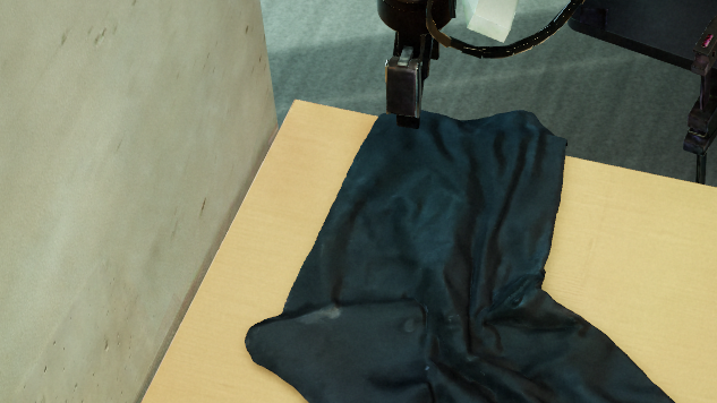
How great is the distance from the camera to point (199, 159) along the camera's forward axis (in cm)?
239.3

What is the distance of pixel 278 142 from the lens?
255.8 centimetres

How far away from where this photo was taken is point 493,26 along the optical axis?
7.730 feet

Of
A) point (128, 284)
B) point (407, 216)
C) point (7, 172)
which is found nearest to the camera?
point (7, 172)

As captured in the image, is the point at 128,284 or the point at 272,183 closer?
the point at 128,284

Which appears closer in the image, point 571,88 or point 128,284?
point 128,284

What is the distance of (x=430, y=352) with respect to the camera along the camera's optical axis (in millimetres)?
2364

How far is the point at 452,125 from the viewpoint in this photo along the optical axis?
8.366 ft

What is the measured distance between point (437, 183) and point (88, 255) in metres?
0.441

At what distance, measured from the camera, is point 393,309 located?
2401 millimetres

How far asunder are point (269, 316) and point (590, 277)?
29.9cm

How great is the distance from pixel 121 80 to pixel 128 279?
201mm

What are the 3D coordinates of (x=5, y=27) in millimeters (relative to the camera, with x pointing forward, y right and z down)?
(1933, -261, -129)

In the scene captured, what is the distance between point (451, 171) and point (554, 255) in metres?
0.142

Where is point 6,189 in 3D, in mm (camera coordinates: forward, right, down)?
(1995, -269, -9)

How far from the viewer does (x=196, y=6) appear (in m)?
2.303

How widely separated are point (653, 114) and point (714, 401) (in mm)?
1276

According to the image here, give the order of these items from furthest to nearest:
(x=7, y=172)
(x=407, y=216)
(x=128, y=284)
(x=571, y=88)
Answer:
1. (x=571, y=88)
2. (x=407, y=216)
3. (x=128, y=284)
4. (x=7, y=172)

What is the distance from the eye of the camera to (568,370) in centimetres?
233.8

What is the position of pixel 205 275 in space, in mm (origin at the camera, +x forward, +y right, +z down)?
(2452, -143, 70)

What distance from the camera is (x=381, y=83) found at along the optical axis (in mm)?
3627

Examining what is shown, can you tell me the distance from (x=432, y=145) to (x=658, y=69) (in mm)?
1131

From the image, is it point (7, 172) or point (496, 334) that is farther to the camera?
point (496, 334)
